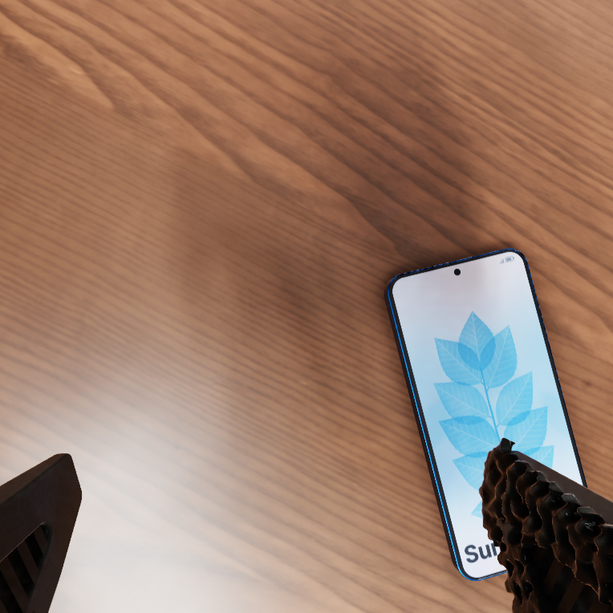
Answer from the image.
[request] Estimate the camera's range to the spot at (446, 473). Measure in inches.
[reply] It's 8.2 inches away.
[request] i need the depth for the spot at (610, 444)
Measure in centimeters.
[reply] Close to 23.1 centimeters.
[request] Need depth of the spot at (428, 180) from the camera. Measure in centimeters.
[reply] Somewhere near 23.8 centimeters.
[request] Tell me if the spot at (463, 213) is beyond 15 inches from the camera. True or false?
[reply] False.
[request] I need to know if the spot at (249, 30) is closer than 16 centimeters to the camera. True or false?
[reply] False.
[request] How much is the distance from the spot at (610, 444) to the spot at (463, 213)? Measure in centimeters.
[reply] Just about 14.8 centimeters.
